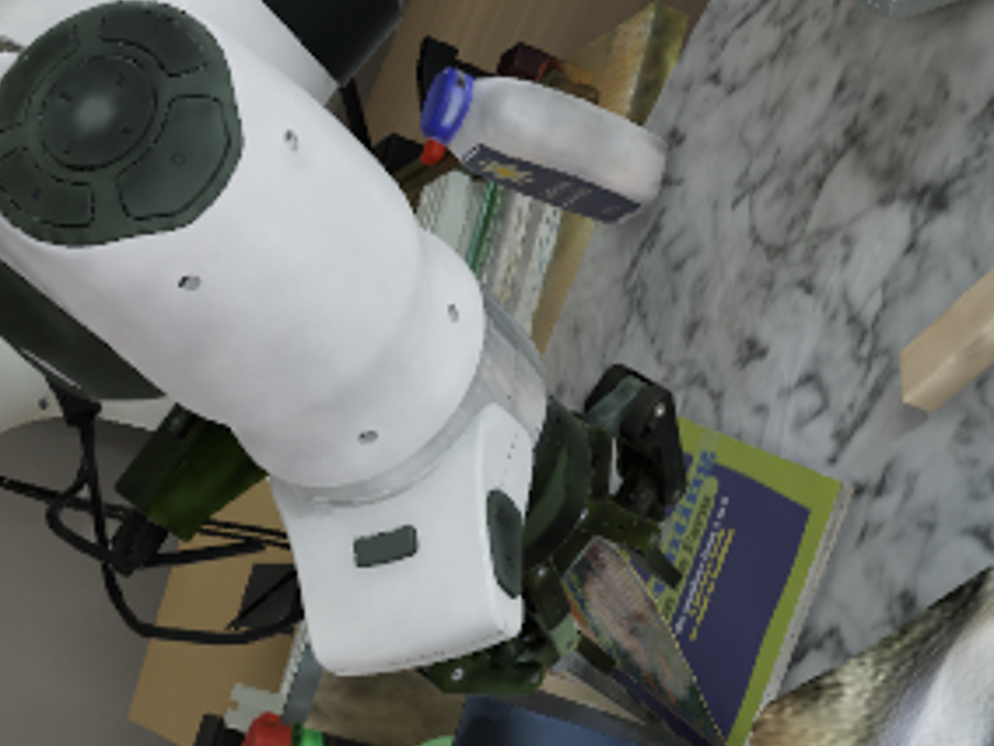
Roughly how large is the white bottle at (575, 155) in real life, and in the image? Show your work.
Real size ≈ 11.8 cm
Edges: (466, 114), (660, 187)
Size in the image = √((660 - 466)² + (187 - 114)²) = 207 px
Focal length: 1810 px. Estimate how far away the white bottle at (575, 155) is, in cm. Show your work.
Distance = focal length × real size / size in the image = 1810 × 11.8 / 207 = 103.2 cm
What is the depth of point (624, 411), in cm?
66.2
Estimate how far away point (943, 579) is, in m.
0.665
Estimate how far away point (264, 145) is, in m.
0.444
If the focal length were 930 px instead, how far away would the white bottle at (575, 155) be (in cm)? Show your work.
Distance = focal length × real size / size in the image = 930 × 11.8 / 207 = 53.0 cm
